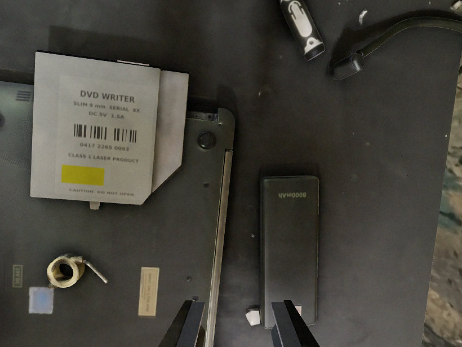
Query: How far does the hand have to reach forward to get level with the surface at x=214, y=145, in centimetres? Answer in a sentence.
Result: The along-axis distance from the fingertips to the surface at x=214, y=145 works out to 10.6 centimeters.
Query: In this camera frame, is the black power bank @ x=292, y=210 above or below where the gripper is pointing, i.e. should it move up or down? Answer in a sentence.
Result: In the camera picture, the vertical way to aim at the black power bank @ x=292, y=210 is up.
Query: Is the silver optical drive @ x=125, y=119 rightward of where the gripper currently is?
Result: no
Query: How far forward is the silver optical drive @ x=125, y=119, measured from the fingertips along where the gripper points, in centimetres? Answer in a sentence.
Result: The approach-axis offset between the TCP and the silver optical drive @ x=125, y=119 is 8.3 centimeters.
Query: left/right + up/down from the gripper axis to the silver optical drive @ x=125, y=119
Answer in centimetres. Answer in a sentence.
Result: The in-plane displacement from the gripper axis to the silver optical drive @ x=125, y=119 amounts to 9.9 centimeters to the left and 13.5 centimeters up.
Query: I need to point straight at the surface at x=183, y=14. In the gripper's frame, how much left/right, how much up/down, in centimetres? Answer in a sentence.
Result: To line the gripper up with the surface at x=183, y=14 in its own frame, it should move 5.4 centimeters to the left and 24.5 centimeters up.
